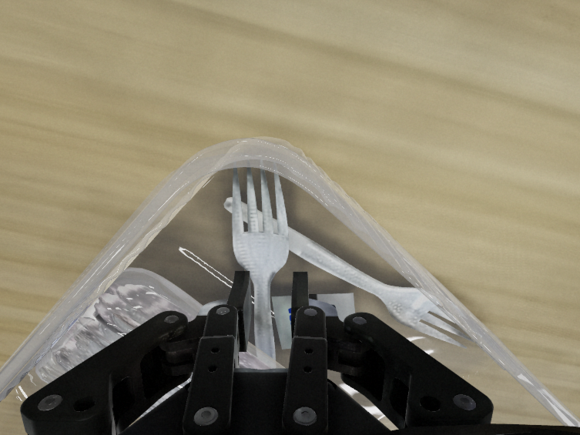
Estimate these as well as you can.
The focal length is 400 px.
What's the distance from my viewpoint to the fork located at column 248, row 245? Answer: Approximately 19.4 cm.
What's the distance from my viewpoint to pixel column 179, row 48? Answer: Approximately 15.7 cm.
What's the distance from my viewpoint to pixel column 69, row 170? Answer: Approximately 18.2 cm.
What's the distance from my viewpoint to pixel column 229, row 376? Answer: Approximately 11.8 cm.
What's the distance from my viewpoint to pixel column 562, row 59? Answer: Approximately 16.1 cm.
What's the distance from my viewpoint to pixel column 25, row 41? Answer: Approximately 15.6 cm.
